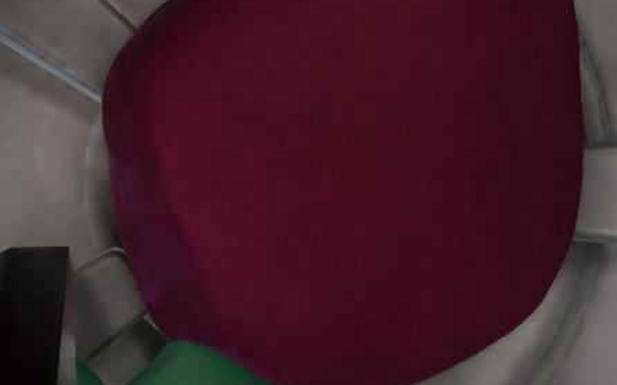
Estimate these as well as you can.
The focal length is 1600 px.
Depth estimate for the surface at (60, 370), please.
Roughly 132 millimetres.

Find the real distance, not the image one, between the pink beet toy seen at (353, 166) and the surface at (610, 225).
I'd say 53 millimetres.

What is the Euclidean distance between the surface at (567, 331) and the surface at (105, 191)?
~74 millimetres

Which sits in front relative to the camera, the surface at (610, 225) or the pink beet toy seen at (353, 166)?
The pink beet toy seen at (353, 166), by the look of it.

Could you work out the distance between the surface at (60, 370) and the surface at (577, 357)?
approx 130 millimetres

Estimate how far from the lens the surface at (594, 352) is.
It's 247 millimetres away.

